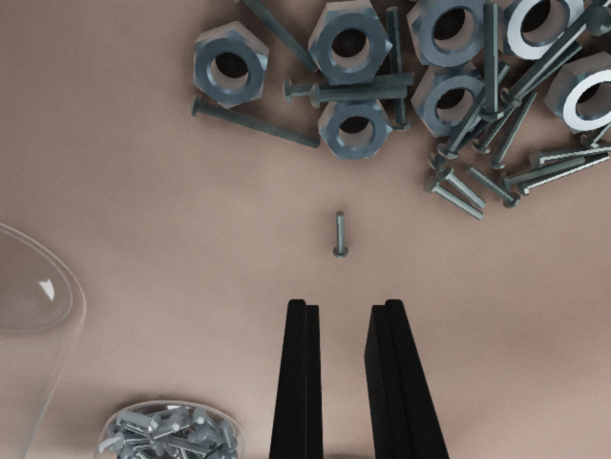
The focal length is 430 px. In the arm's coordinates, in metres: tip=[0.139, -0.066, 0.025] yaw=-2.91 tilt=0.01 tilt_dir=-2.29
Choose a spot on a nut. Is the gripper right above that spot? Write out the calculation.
Nut: pixel (427, 46)
Spot straight below the gripper: (331, 204)
Gap right in the picture ≈ 0.019 m
Gap up in the picture ≈ 0.055 m
Picture right, in the arm's axes = (cos(yaw), sin(yaw)) = (cos(-2.91), sin(-2.91)) = (-0.973, -0.230)
Picture up, in the arm's axes = (-sin(yaw), cos(yaw)) = (0.230, -0.973)
Move = gap right × picture right + gap up × picture up = 0.019 × (-0.973, -0.230) + 0.055 × (0.230, -0.973) = (-0.006, -0.058) m
New position = tip + move = (0.139, -0.066) + (-0.006, -0.058) = (0.133, -0.124) m
Length of the move = √((-0.006)² + (-0.058)²) = 0.058 m
Lined up (within 0.02 m)? 0.058 ≥ 0.02, so no
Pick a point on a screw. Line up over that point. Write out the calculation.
Screw: pixel (367, 94)
Spot straight below the gripper: (331, 204)
Gap right in the picture ≈ 0.006 m
Gap up in the picture ≈ 0.043 m
Picture right, in the arm's axes = (cos(yaw), sin(yaw)) = (cos(-2.91), sin(-2.91)) = (-0.973, -0.230)
Picture up, in the arm's axes = (-sin(yaw), cos(yaw)) = (0.230, -0.973)
Move = gap right × picture right + gap up × picture up = 0.006 × (-0.973, -0.230) + 0.043 × (0.230, -0.973) = (0.004, -0.043) m
New position = tip + move = (0.139, -0.066) + (0.004, -0.043) = (0.143, -0.109) m
Length of the move = √(0.004² + (-0.043)²) = 0.043 m
Lined up to begin with (within 0.02 m)? 0.043 ≥ 0.02, so no
